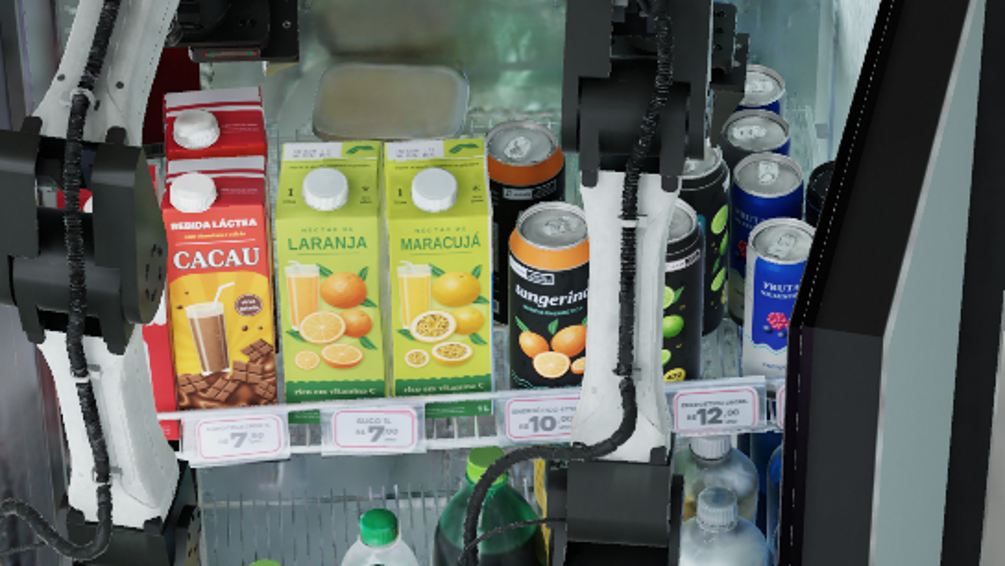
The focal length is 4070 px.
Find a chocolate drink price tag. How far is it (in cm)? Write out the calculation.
Position in the image: (207, 446)
Opposite edges: (183, 441), (288, 434)
Size in pixels = √((288 − 183)² + (441 − 434)²) = 105 px
Real size ≈ 7.6 cm
Depth = focal length × real size / size in pixels = 4070 × 7.6 / 105 = 294.6 cm
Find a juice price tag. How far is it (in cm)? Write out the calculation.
Position in the image: (359, 437)
Opposite edges: (321, 432), (424, 427)
Size in pixels = √((424 − 321)² + (432 − 427)²) = 103 px
Real size ≈ 7.5 cm
Depth = focal length × real size / size in pixels = 4070 × 7.5 / 103 = 296.4 cm
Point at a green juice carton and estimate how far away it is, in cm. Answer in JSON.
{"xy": [442, 356], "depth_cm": 292.9}
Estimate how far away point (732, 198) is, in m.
2.973
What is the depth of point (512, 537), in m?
3.048
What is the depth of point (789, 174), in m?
2.970
